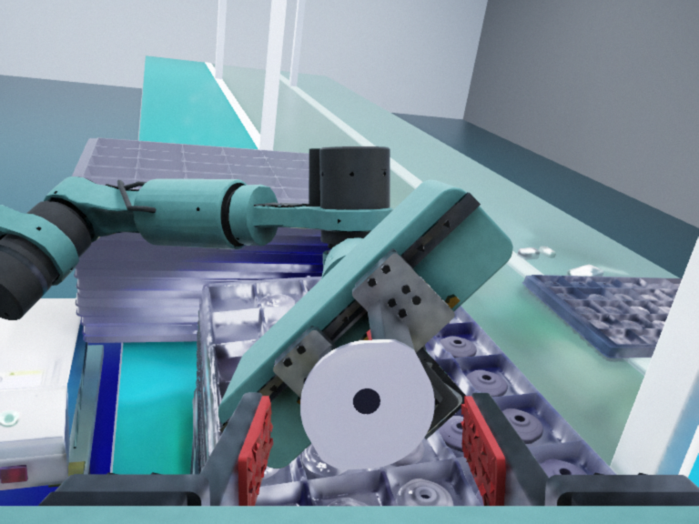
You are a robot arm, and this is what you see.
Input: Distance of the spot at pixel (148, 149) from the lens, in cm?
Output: Close to 104.5 cm.
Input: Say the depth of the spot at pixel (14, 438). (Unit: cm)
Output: Depth: 66.5 cm.
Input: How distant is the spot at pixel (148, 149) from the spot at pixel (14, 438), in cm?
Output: Roughly 54.0 cm.
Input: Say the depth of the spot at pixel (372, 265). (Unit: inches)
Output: Its depth is about 10.6 in.
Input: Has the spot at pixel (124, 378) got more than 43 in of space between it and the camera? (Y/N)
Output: N
